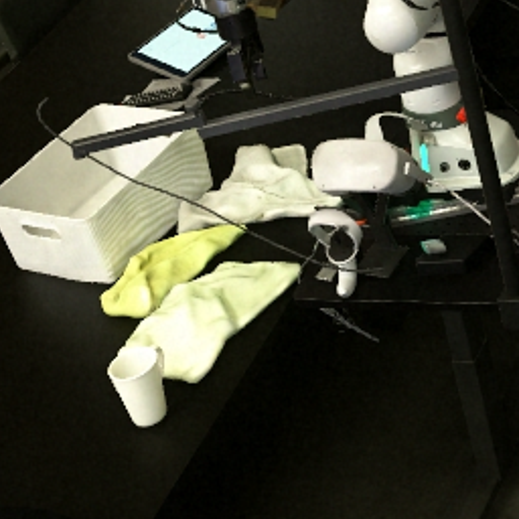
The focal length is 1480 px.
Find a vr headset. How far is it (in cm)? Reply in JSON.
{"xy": [351, 155], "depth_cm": 248.5}
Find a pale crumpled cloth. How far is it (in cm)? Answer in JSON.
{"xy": [189, 357], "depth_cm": 259.4}
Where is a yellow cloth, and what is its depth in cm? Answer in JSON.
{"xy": [177, 258], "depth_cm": 284.9}
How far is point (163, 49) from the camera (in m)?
3.540
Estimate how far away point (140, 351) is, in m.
2.495
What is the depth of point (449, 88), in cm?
256.5
